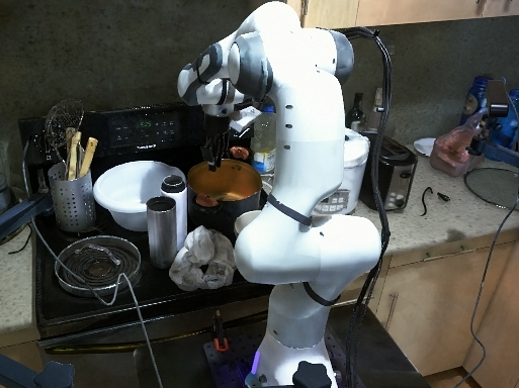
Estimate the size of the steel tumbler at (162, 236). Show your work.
Real span ≈ 20.1 cm
Edges: (160, 196), (164, 268)
Apparent span = √((164 - 160)² + (268 - 196)²) = 72 px
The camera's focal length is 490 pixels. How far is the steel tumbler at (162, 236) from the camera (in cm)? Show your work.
Depth = focal length · real span / apparent span = 490 · 20.1 / 72 = 136.8 cm
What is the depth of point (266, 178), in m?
1.864
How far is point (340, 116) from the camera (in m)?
0.766
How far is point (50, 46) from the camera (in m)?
1.496
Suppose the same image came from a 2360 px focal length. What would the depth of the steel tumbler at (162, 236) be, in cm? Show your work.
Depth = focal length · real span / apparent span = 2360 · 20.1 / 72 = 658.8 cm
